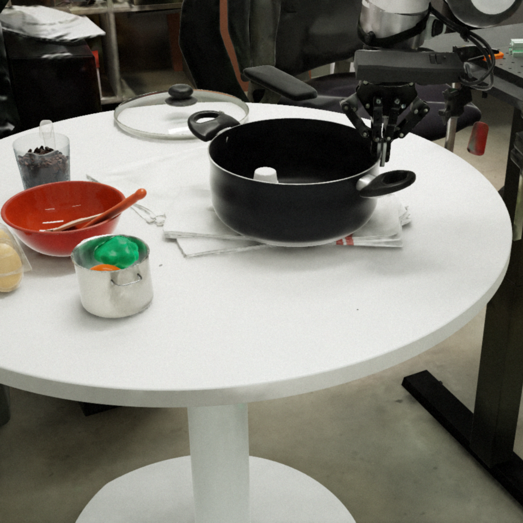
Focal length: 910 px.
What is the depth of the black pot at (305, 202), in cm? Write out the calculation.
Actual span ~ 26.4 cm
Edge pixels: (209, 175), (399, 190)
Span in pixels = sqrt((399 - 209)**2 + (190 - 175)**2) = 191 px
Depth = focal length * actual span / span in pixels = 910 * 26.4 / 191 = 125.8 cm
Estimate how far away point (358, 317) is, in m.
1.099
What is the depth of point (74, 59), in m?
2.662
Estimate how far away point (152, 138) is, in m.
1.574
